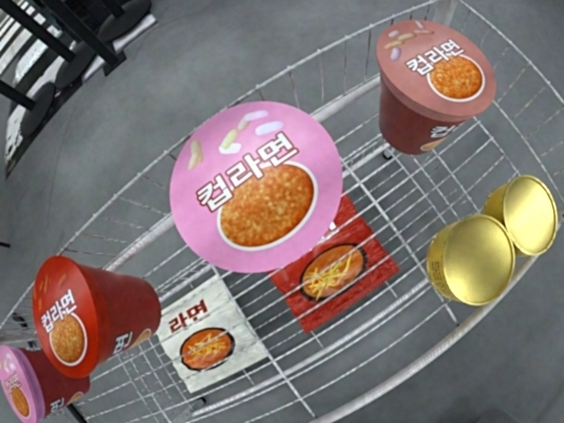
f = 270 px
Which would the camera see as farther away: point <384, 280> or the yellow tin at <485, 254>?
I'd go with point <384, 280>.
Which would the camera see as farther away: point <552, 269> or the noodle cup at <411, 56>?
I'd go with point <552, 269>.
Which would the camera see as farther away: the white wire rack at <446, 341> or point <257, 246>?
I'd go with the white wire rack at <446, 341>.
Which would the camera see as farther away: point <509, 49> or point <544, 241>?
I'd go with point <509, 49>.
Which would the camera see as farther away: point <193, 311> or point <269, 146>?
I'd go with point <193, 311>.
